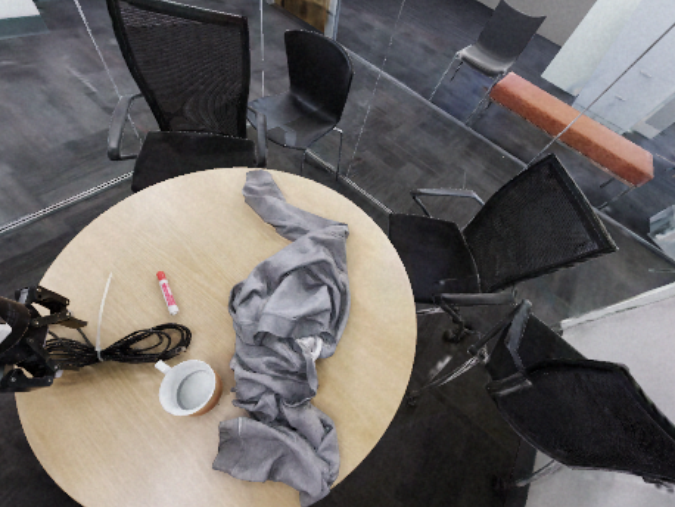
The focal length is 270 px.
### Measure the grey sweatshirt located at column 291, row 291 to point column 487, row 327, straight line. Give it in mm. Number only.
1524

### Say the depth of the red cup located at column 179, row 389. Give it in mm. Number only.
558

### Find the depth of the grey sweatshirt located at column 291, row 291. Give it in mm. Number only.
667

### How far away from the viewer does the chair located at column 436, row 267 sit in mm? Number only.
1203

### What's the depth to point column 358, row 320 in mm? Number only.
723

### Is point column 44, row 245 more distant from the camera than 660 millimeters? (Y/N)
Y

